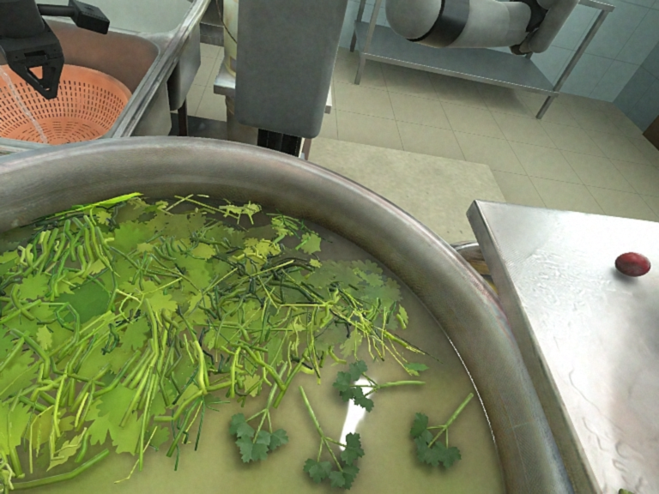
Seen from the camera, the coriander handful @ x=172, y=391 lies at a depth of 34.7 centimetres.
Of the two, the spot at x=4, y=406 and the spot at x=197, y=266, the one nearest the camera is the spot at x=4, y=406.
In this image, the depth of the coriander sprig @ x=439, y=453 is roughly 35.6 centimetres.
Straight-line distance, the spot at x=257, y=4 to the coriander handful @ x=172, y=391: 57.5 centimetres.
